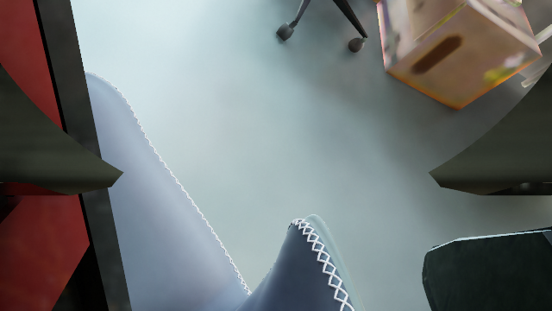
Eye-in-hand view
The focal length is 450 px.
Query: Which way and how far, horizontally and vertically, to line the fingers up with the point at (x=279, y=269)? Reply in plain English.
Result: That's 0.005 metres to the right and 0.185 metres down.
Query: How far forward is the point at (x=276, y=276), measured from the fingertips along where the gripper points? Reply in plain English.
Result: 0.197 metres.
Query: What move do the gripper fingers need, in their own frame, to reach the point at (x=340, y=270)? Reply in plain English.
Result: It needs 0.050 metres to the right, 0.150 metres down and 0.158 metres forward.
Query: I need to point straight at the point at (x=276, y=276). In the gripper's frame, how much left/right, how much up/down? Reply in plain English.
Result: The sideways and vertical offset from the gripper's axis to the point at (x=276, y=276) is 0.002 metres to the right and 0.190 metres down.
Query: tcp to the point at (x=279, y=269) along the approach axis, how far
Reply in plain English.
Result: Around 0.200 metres forward.
